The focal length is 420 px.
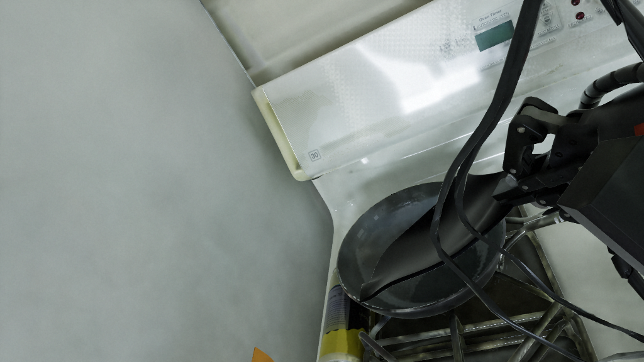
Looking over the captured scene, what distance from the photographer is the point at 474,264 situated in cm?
48.0

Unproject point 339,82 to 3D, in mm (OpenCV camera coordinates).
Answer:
(24, -138, 580)

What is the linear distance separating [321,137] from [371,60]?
131mm

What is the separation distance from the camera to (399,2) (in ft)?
2.361

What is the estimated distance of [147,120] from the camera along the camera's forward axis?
44.3cm

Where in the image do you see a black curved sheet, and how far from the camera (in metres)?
(406, 259), 0.435 metres

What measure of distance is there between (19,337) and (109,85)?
9.59 inches

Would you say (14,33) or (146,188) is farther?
(146,188)

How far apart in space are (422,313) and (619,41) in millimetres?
393

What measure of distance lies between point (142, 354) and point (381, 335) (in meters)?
0.286

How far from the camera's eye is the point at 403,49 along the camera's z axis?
54.7 cm

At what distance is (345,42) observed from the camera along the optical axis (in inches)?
30.24

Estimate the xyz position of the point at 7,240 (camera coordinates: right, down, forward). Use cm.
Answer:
(-21.3, 4.0, 28.2)

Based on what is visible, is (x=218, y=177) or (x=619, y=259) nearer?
(x=619, y=259)

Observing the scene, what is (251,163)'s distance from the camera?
60.9 cm

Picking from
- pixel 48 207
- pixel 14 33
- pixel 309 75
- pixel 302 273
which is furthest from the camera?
pixel 302 273

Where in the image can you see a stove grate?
(456,329)

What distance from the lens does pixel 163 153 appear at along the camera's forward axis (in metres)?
0.449

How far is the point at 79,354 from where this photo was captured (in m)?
0.299
